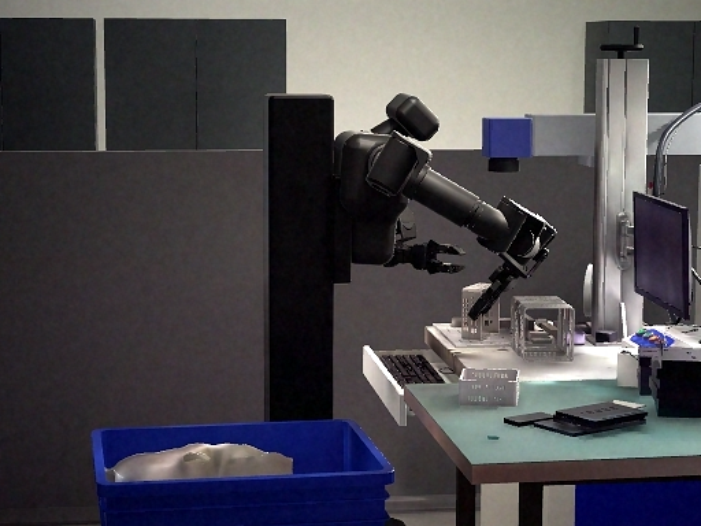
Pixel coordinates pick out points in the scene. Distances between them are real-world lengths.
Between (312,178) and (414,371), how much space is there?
607mm

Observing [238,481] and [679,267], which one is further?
[679,267]

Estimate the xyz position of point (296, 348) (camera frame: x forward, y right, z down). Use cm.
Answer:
(407.6, -13.6, 21.5)

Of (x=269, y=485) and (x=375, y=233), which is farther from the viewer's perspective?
(x=375, y=233)

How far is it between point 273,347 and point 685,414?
1.091 metres

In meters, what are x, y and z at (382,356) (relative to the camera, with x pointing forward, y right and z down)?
(4.460, 0.088, 0.258)

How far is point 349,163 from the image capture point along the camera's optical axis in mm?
3995

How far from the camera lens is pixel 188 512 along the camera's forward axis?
10.763ft

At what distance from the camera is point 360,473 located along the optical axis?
10.898ft

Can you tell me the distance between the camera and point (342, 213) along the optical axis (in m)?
4.032

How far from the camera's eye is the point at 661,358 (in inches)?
136.07

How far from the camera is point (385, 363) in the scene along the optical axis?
14.395ft

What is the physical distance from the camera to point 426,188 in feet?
12.651

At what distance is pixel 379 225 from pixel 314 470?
654mm

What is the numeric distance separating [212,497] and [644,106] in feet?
5.669

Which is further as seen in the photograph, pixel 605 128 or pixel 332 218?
pixel 605 128

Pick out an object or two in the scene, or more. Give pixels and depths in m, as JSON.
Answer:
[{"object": "dark box", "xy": [686, 365], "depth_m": 3.429}, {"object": "black computer monitor", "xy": [653, 215], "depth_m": 4.117}, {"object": "small white box", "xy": [629, 374], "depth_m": 3.800}]

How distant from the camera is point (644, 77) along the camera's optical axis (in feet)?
14.132
